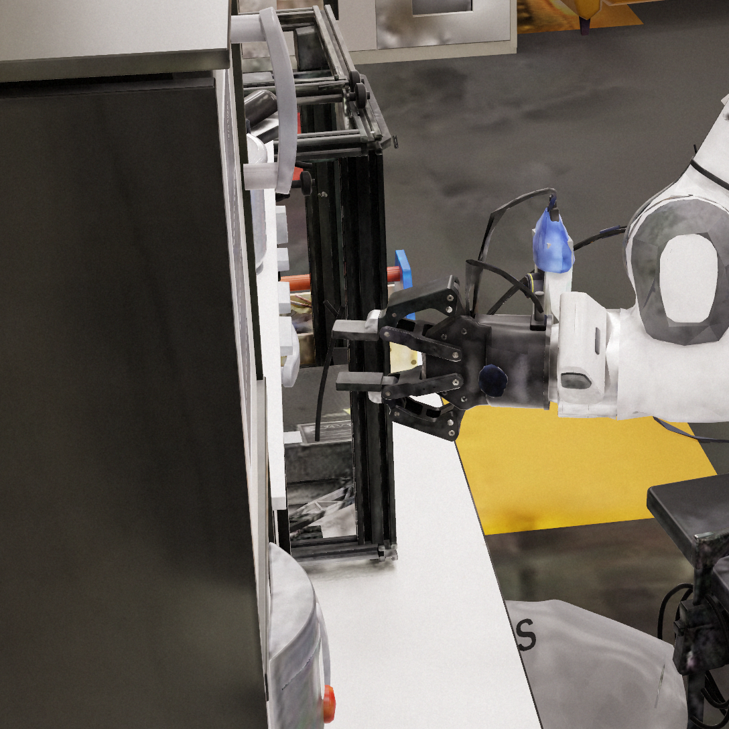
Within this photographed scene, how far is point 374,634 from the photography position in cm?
190.0

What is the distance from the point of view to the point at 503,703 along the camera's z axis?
179.2cm

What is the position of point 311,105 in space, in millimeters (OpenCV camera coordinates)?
(-61, -295, 2184)

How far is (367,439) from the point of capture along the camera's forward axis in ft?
6.322

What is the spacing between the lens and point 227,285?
732 mm

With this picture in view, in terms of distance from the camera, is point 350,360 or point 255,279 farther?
point 350,360

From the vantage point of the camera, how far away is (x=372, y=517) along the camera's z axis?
6.461 feet

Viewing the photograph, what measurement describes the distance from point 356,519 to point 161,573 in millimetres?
1201

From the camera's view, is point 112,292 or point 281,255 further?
point 281,255

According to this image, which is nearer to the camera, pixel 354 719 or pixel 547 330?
pixel 547 330

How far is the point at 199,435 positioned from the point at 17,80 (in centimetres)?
16.0

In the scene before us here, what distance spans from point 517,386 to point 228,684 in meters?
0.729

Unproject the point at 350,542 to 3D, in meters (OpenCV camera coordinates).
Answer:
(-0.014, 0.185, 1.996)

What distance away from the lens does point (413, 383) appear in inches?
60.91

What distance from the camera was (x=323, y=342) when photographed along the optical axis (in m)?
2.323

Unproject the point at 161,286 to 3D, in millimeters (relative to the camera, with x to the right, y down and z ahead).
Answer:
(-77, -30, 731)

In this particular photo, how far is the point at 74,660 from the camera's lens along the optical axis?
80.5cm

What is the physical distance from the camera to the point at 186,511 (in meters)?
0.776

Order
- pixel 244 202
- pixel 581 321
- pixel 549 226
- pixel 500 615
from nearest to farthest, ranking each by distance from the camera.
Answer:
pixel 244 202
pixel 581 321
pixel 549 226
pixel 500 615

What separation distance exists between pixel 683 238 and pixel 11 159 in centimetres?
84.4

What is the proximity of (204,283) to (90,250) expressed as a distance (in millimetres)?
45

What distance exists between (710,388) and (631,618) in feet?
6.536

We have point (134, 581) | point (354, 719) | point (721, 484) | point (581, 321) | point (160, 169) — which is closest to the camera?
point (160, 169)
